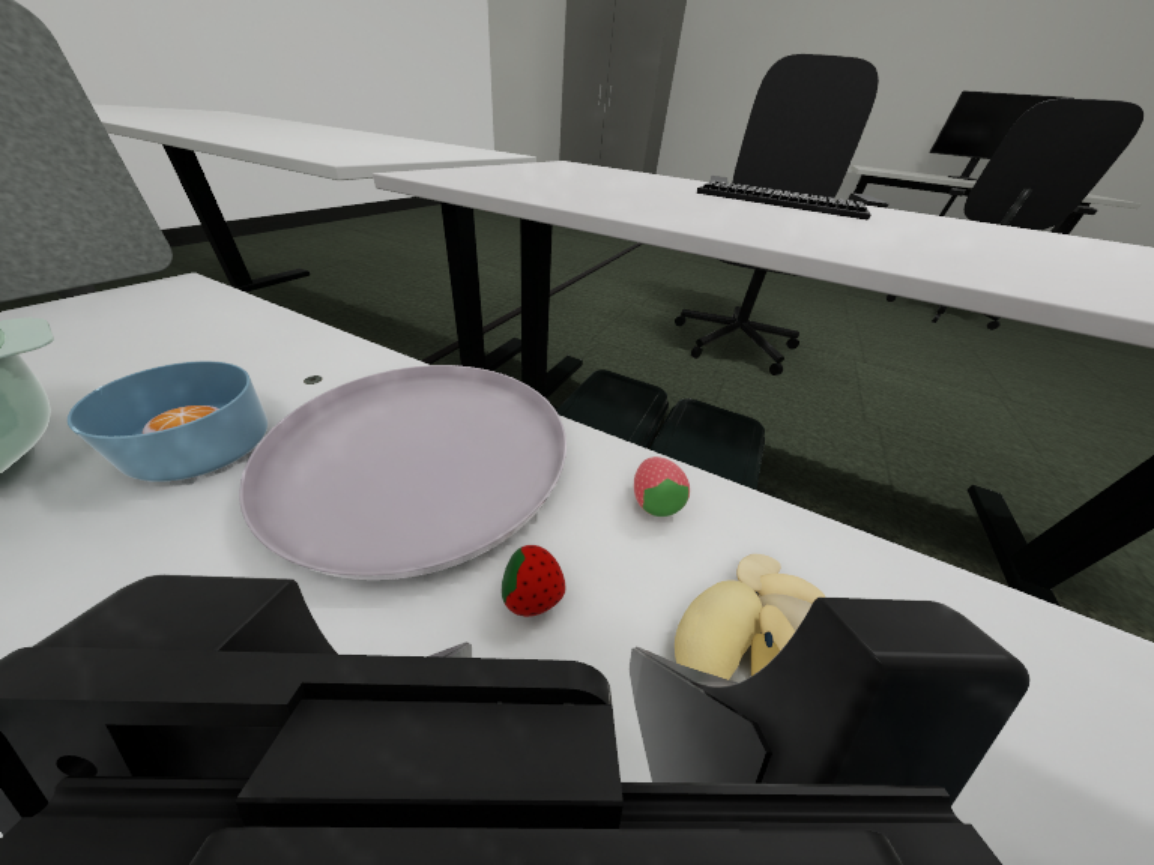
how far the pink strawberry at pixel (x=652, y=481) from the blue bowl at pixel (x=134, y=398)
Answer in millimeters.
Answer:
464
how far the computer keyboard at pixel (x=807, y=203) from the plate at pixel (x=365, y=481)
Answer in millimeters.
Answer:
991
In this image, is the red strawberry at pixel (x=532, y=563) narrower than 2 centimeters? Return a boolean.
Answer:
false
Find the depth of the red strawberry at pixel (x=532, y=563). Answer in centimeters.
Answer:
24.1
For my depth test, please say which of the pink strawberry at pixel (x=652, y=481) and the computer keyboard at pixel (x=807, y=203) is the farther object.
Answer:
computer keyboard
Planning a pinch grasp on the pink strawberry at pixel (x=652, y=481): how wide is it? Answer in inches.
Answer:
1.8
